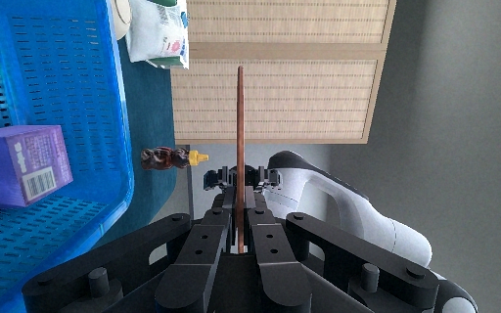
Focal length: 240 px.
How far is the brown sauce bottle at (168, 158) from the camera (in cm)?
58.0
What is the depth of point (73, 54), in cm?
26.1
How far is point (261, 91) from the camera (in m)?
1.243
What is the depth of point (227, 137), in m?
1.335
